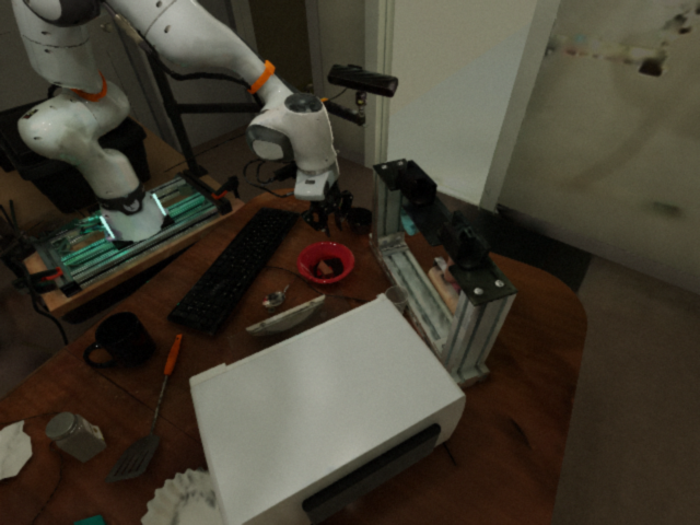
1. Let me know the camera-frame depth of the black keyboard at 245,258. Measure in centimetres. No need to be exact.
100
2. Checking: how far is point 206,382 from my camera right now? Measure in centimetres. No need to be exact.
56
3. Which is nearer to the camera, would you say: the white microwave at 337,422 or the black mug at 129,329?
white microwave
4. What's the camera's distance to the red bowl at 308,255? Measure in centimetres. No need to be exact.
98
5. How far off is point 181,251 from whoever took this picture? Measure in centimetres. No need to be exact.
116
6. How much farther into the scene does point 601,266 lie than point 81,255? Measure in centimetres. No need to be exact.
98
